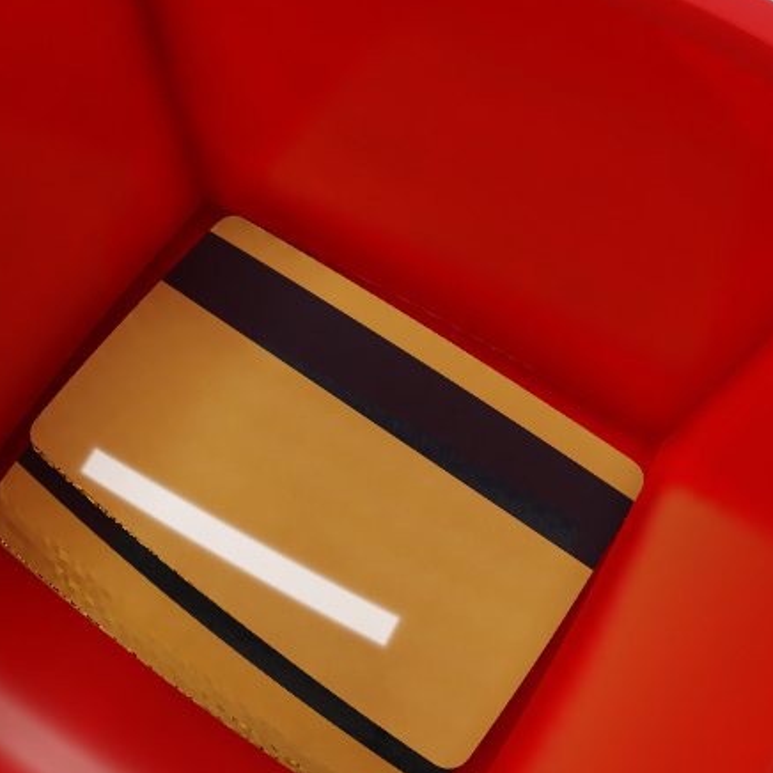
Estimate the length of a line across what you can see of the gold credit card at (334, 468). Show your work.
Actual size ~ 5.4 cm
Edges: (233, 616), (430, 329)
Size in the image = sqrt((430 - 233)**2 + (616 - 329)**2) = 348 px
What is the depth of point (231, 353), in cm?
11.1
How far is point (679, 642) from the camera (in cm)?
5.7
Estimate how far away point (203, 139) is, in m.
0.12
